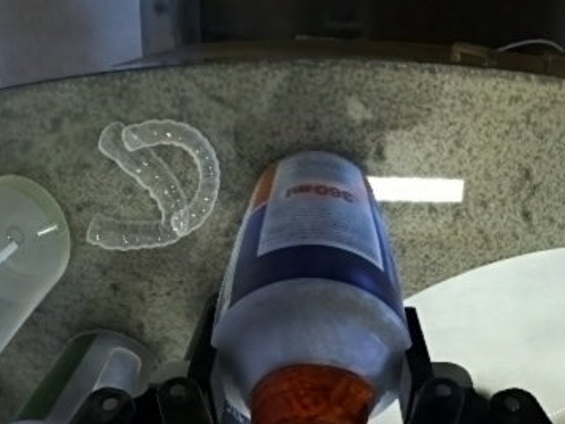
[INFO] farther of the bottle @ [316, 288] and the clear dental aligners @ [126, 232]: the clear dental aligners
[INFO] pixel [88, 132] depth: 9.6 inches
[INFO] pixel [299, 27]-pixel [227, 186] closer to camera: pixel [227, 186]
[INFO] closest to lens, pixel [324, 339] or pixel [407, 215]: pixel [324, 339]
